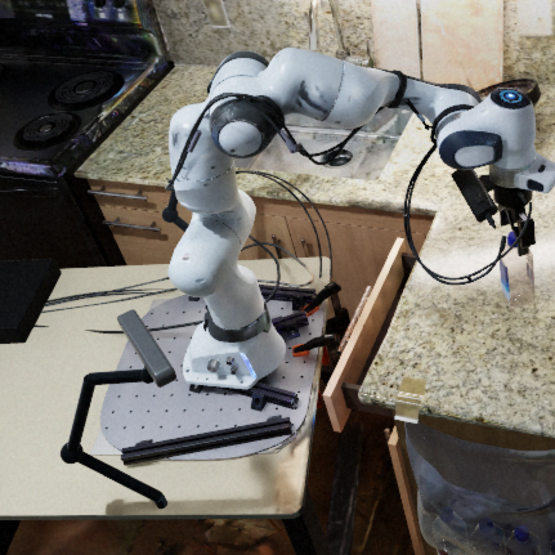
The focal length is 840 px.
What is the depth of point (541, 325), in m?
1.726
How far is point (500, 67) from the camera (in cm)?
237.7
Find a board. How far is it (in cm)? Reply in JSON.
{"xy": [398, 25], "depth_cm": 242.7}
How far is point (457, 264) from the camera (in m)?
1.899
